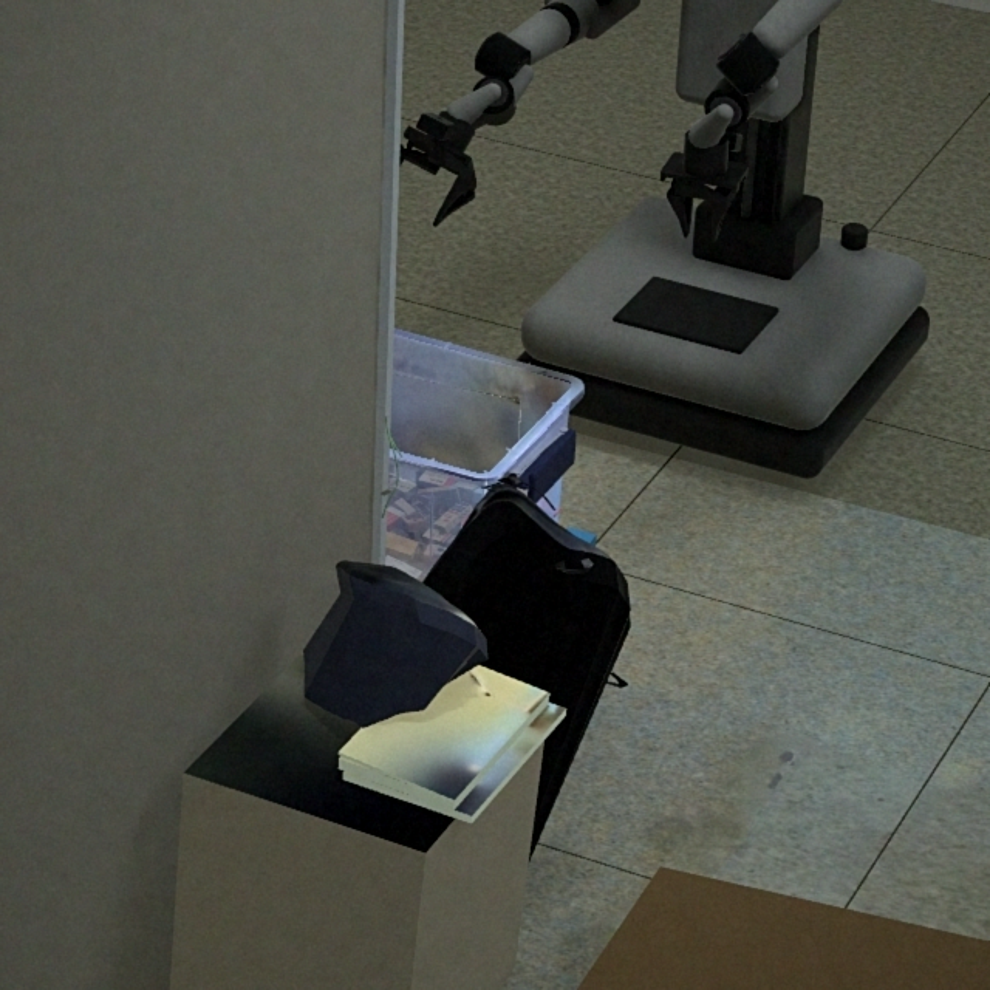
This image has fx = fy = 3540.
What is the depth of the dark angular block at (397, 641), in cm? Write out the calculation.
True size ~ 18.0 cm
Endpoints: (358, 726), (424, 584)
Size in the image = sqrt((424 - 358)**2 + (726 - 584)**2) = 157 px
Distance from the camera = focal length * true size / size in the image = 3540 * 18.0 / 157 = 405.9 cm
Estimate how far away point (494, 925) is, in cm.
397.4
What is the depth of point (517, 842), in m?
3.95
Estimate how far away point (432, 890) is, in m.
3.73
